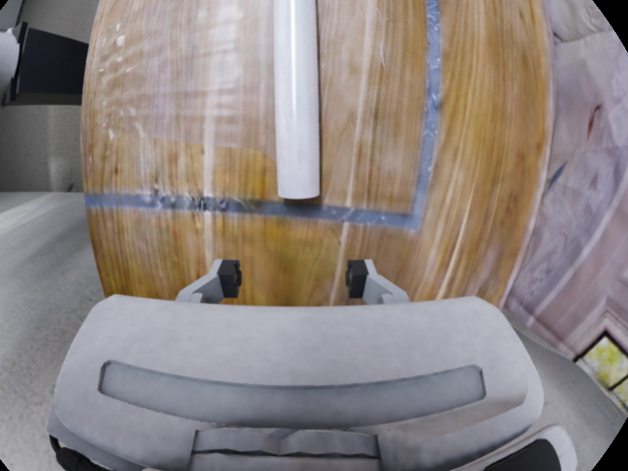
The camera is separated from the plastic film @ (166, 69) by 231 millimeters.
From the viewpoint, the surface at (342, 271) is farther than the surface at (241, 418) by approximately 276 millimeters.
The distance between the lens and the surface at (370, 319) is 98 millimeters.
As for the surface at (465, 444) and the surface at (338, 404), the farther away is the surface at (338, 404).
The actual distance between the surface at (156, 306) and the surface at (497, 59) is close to 455 millimeters.
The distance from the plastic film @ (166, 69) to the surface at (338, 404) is 354 millimeters.
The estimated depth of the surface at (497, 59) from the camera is 238 millimeters.
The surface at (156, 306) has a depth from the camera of 97 millimeters.
